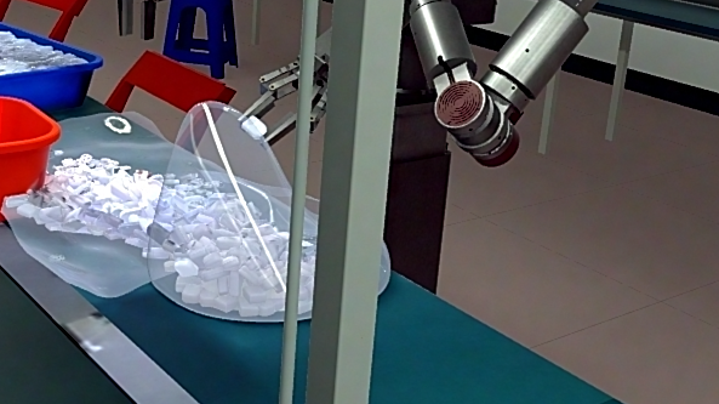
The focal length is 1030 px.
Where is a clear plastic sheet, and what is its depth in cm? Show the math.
Location: (83, 251)
Endpoints: (11, 228), (149, 282)
Size in pixels = sqrt((149 - 11)**2 + (282 - 228)**2) = 148 px
Real size ~ 19.4 cm
Distance = focal length * real size / size in pixels = 1030 * 19.4 / 148 = 135.0 cm
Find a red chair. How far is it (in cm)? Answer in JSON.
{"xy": [195, 84], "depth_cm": 245.4}
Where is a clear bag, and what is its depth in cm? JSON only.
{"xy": [233, 198], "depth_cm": 126.8}
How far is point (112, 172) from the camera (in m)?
1.65
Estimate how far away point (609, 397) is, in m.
1.13
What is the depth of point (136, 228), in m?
1.40
